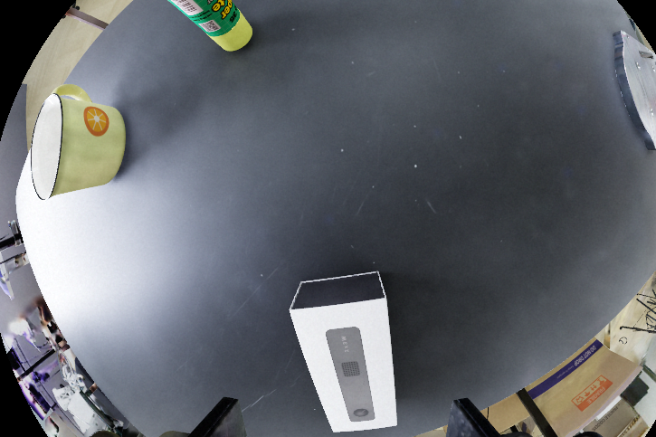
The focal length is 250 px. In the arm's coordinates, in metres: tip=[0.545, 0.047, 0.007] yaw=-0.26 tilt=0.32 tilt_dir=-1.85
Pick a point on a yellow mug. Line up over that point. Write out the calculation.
Yellow mug: pixel (95, 152)
Where the gripper would land: (346, 324)
Error right in the picture: about -0.219 m
Error up in the picture: about 0.137 m
Picture right, in the arm's axes = (cos(yaw), sin(yaw)) = (cos(-0.26), sin(-0.26)) = (0.966, -0.257)
Picture up, in the arm's axes = (-sin(yaw), cos(yaw)) = (0.257, 0.966)
Move = error right * picture right + error up * picture up = -0.219 * (0.966, -0.257) + 0.137 * (0.257, 0.966) = (-0.176, 0.189) m
Goal = tip + move = (0.545, 0.047) + (-0.176, 0.189) = (0.369, 0.236) m
Distance to move = sqrt((-0.176)^2 + 0.189^2) = 0.258 m
Lined up already (within 0.02 m)? 0.258 >= 0.02, so no
